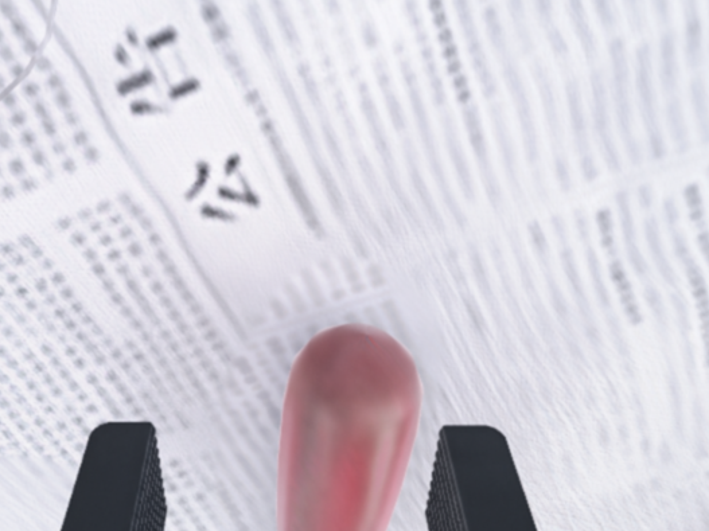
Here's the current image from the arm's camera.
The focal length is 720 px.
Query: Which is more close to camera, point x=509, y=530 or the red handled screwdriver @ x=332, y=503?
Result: Point x=509, y=530.
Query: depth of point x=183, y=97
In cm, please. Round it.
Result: 11 cm.
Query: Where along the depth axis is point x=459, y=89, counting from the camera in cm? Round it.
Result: 12 cm.
